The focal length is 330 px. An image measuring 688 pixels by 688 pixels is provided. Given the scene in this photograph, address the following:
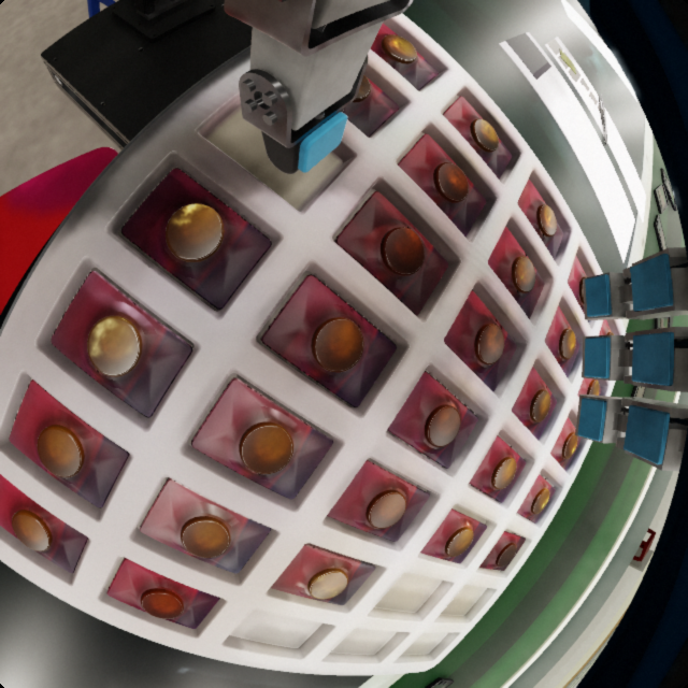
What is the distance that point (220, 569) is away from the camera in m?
0.123

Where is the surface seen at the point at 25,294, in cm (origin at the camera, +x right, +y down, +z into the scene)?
(-11.5, -1.8, 8.0)

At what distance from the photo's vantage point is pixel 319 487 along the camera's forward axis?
0.130 m

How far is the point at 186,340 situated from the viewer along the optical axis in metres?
0.114

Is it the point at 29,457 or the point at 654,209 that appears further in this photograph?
the point at 654,209

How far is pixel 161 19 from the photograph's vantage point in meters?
0.370

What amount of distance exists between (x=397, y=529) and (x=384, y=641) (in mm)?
115

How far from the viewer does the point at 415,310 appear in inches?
5.80

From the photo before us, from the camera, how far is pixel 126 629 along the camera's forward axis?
0.097 meters

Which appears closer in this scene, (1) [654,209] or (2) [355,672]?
(2) [355,672]

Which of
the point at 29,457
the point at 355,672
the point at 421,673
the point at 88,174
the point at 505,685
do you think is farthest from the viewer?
the point at 505,685

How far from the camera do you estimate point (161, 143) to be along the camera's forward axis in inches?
3.73

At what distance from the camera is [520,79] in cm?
23.1

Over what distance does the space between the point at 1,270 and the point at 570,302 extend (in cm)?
65.4

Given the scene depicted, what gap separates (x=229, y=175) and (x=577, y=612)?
0.989 m

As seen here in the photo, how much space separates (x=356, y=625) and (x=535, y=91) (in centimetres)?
48.5

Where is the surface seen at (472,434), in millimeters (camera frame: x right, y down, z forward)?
(70, 49, 167)
